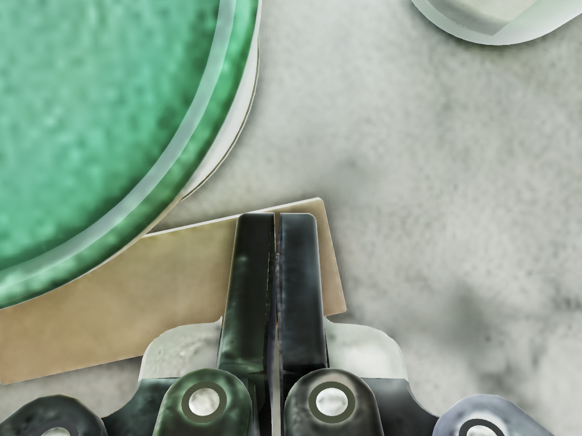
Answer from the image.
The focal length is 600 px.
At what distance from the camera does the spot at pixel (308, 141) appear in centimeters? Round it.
14 centimeters.
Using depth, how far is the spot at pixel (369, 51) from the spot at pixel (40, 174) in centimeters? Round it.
9 centimeters.
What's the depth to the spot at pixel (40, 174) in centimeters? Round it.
7 centimeters.
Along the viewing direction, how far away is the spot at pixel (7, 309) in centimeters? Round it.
13 centimeters.
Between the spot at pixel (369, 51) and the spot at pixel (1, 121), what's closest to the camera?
The spot at pixel (1, 121).
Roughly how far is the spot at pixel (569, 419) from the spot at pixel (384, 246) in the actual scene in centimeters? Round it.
6 centimeters.
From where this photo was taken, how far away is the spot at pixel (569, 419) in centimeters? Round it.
14 centimeters.
